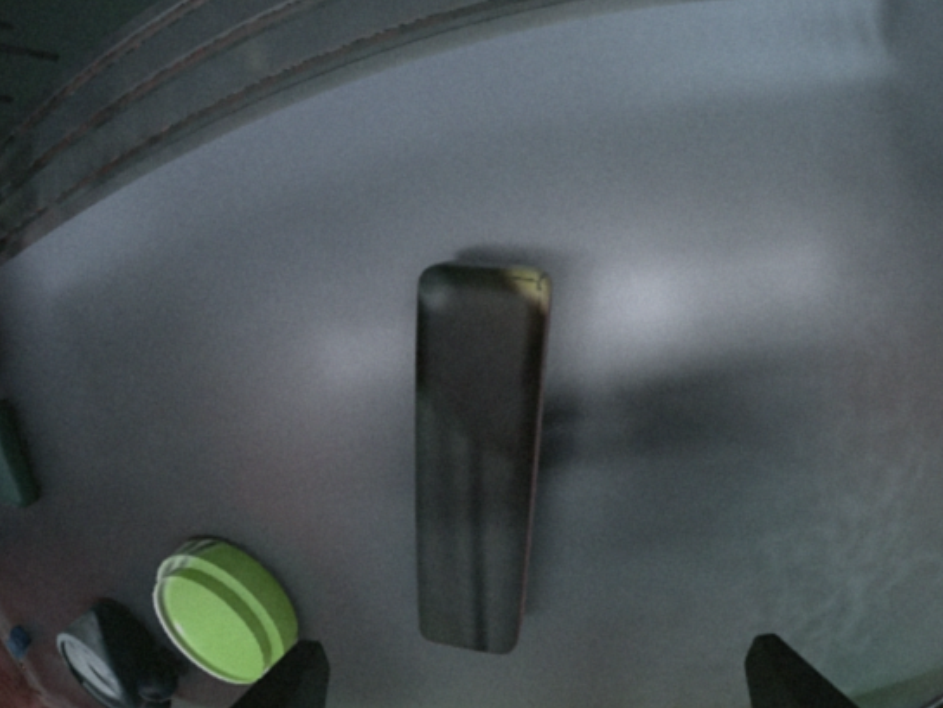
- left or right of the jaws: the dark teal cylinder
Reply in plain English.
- To grasp the dark teal cylinder, the jaws have to slide left.
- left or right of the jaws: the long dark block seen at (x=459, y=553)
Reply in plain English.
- To grasp the long dark block seen at (x=459, y=553), the jaws have to slide left.
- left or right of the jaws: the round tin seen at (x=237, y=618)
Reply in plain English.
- To grasp the round tin, the jaws have to slide left.
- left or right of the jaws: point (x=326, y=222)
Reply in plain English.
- To grasp point (x=326, y=222), the jaws have to slide left.
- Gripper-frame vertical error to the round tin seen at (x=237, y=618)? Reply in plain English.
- The up/down move of the end effector in its own frame that lines it up with the round tin seen at (x=237, y=618) is 10.4 centimetres down.
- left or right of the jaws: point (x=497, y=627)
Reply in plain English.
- To grasp point (x=497, y=627), the jaws have to slide left.
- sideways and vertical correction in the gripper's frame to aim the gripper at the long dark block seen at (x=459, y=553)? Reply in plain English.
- The sideways and vertical offset from the gripper's axis to the long dark block seen at (x=459, y=553) is 2.6 centimetres left and 4.4 centimetres down.
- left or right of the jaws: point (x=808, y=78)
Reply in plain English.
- To grasp point (x=808, y=78), the jaws have to slide right.
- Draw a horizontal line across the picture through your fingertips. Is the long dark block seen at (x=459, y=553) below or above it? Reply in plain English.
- The long dark block seen at (x=459, y=553) appears above the fingertips in the picture.
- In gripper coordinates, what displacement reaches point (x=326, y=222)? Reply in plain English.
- Using the gripper's own axes, the move from the fingertips to point (x=326, y=222) is 7.8 centimetres left, 6.6 centimetres up and 13.6 centimetres forward.
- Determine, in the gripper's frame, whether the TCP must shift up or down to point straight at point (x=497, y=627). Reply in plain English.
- For pointing at point (x=497, y=627), the required vertical shift in gripper coordinates is down.
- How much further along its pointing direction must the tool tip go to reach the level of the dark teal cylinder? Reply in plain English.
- To be level with the dark teal cylinder, the gripper must still advance 9.1 centimetres.
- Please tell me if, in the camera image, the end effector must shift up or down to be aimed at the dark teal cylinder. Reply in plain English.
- From the wrist cam's viewpoint, getting the tool on the dark teal cylinder means going down.
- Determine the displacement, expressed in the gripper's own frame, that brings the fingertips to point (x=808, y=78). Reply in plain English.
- The TCP reaches point (x=808, y=78) after a tool-frame translation of 9.9 centimetres right, 12.4 centimetres up and 11.9 centimetres forward.
